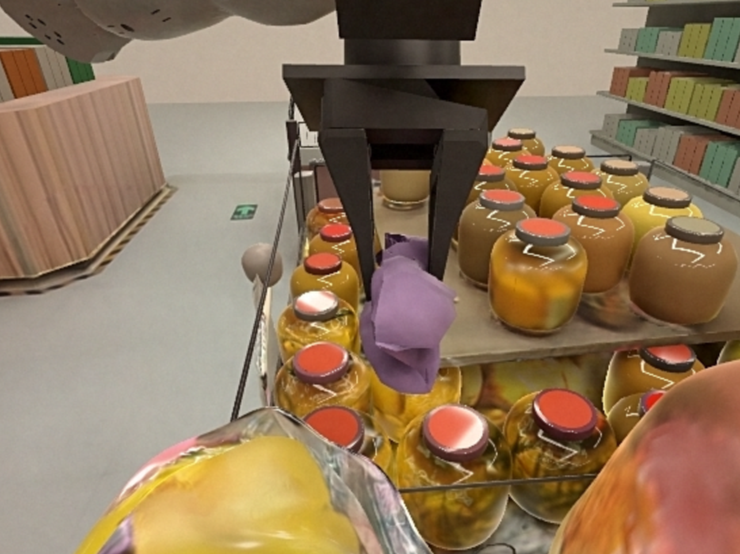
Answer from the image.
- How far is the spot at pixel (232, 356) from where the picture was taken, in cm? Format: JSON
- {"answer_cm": 193.9}
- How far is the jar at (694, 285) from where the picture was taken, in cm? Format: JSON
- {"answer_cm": 56.5}
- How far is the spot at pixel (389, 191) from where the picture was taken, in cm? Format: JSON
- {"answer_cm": 105.2}
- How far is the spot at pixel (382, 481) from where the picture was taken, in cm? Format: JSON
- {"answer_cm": 23.9}
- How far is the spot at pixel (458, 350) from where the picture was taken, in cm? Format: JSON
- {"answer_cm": 59.3}
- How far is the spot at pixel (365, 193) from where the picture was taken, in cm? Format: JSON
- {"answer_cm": 19.6}
